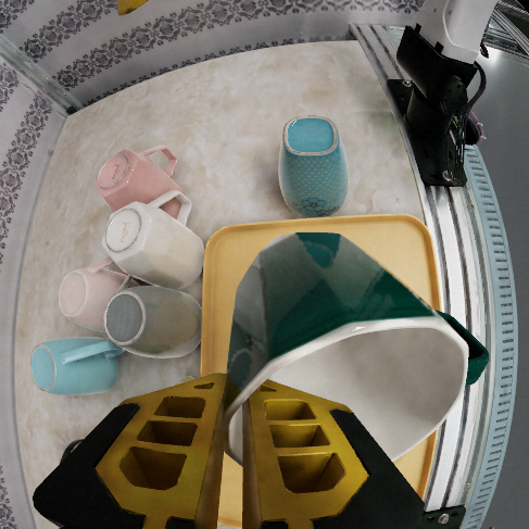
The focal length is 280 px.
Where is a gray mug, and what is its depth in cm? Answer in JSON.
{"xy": [168, 315], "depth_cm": 25.8}
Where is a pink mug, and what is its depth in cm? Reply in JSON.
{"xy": [148, 178], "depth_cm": 28.7}
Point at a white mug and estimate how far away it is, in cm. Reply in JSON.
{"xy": [154, 257], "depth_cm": 26.0}
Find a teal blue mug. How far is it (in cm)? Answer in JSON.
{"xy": [323, 158], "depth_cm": 21.5}
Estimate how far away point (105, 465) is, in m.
0.04
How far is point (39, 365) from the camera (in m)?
0.27
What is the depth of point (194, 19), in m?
0.39
